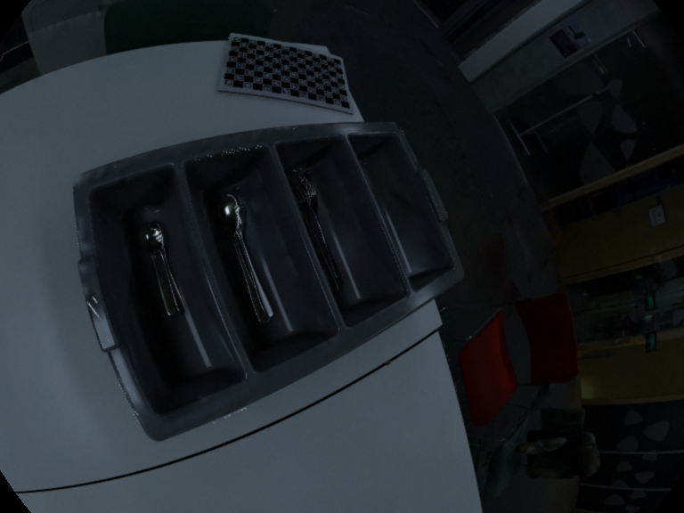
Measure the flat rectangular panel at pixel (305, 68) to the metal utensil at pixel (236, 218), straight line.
~41.5 centimeters

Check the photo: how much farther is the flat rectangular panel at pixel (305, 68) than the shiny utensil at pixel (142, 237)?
~21.7 centimeters

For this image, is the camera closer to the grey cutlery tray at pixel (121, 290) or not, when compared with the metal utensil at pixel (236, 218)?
yes

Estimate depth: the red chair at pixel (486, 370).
~101.3 centimeters

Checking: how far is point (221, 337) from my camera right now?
~31.2 centimeters

